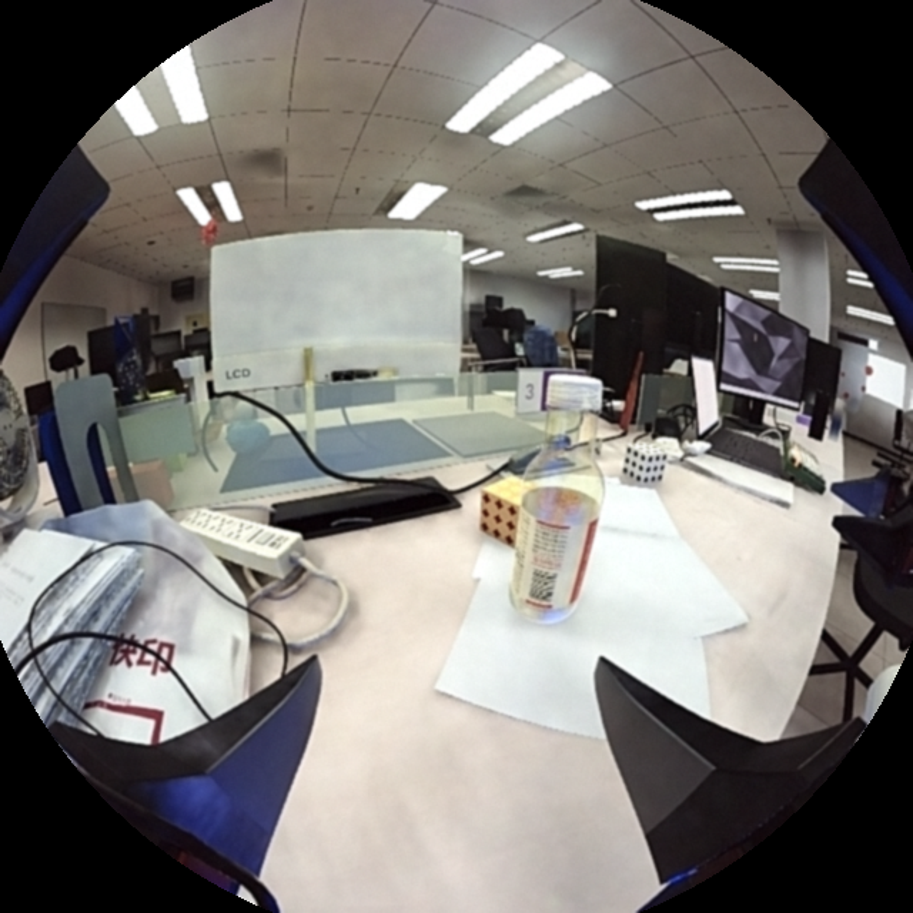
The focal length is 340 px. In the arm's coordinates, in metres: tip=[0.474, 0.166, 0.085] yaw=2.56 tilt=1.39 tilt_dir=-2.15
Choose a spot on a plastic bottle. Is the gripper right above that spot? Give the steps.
Plastic bottle: pixel (548, 555)
Where the gripper would land: (457, 783)
Offset right in the picture ~ 0.065 m
Offset up in the picture ~ 0.135 m
Picture right, in the arm's axes = (cos(yaw), sin(yaw)) = (cos(2.56), sin(2.56)) = (-0.836, 0.549)
Picture up, in the arm's axes = (-sin(yaw), cos(yaw)) = (-0.549, -0.836)
Move = offset right * picture right + offset up * picture up = 0.065 * (-0.836, 0.549) + 0.135 * (-0.549, -0.836) = (-0.128, -0.077) m
Target = tip + move = (0.474, 0.166) + (-0.128, -0.077) = (0.346, 0.089) m
Length of the move = sqrt((-0.128)**2 + (-0.077)**2) = 0.149 m
Lined up (within 0.02 m)? 0.149 >= 0.02, so no
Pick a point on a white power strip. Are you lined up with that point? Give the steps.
White power strip: pixel (217, 529)
Where the gripper would land: (457, 783)
Offset right in the picture ~ -0.263 m
Offset up in the picture ~ 0.194 m
Picture right, in the arm's axes = (cos(yaw), sin(yaw)) = (cos(2.56), sin(2.56)) = (-0.836, 0.549)
Picture up, in the arm's axes = (-sin(yaw), cos(yaw)) = (-0.549, -0.836)
Move = offset right * picture right + offset up * picture up = -0.263 * (-0.836, 0.549) + 0.194 * (-0.549, -0.836) = (0.113, -0.307) m
Target = tip + move = (0.474, 0.166) + (0.113, -0.307) = (0.587, -0.141) m
Length of the move = sqrt(0.113**2 + (-0.307)**2) = 0.327 m
Lined up (within 0.02 m)? 0.327 >= 0.02, so no
